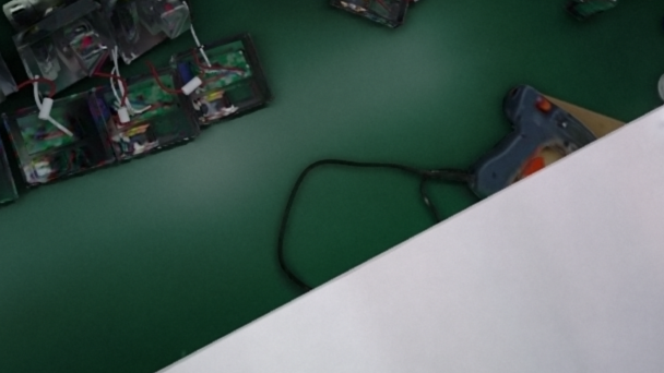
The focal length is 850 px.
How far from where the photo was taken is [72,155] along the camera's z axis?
89.8 centimetres

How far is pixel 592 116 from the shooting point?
111.9 centimetres

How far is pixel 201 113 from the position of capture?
948mm

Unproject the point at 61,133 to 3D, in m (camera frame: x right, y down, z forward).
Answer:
(-0.280, -0.055, 0.887)

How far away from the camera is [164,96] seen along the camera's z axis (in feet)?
3.038

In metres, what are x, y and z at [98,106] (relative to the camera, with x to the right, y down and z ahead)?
(-0.241, -0.083, 0.884)

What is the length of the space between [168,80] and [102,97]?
0.073m

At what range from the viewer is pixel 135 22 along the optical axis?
90.6 centimetres

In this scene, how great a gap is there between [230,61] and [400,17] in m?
0.223

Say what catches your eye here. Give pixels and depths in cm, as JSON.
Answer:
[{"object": "clear plastic case", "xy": [44, 157], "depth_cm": 88.5}]

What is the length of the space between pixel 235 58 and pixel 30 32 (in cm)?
22.3

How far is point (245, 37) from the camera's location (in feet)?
3.125

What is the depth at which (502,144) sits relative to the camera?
1.048 meters

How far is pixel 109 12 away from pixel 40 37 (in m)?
0.071

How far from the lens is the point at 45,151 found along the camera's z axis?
2.911 ft
